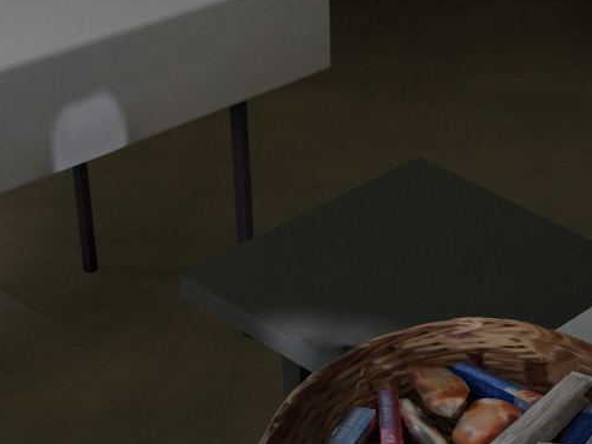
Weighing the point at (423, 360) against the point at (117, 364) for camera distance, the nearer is the point at (423, 360).
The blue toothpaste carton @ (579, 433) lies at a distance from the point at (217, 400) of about 1.54 m.
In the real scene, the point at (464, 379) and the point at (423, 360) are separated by 0.05 m, point to point.
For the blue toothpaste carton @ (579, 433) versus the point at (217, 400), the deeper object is the point at (217, 400).
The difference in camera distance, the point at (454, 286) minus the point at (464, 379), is 0.40 m.
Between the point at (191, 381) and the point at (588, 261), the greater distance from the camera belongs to the point at (191, 381).
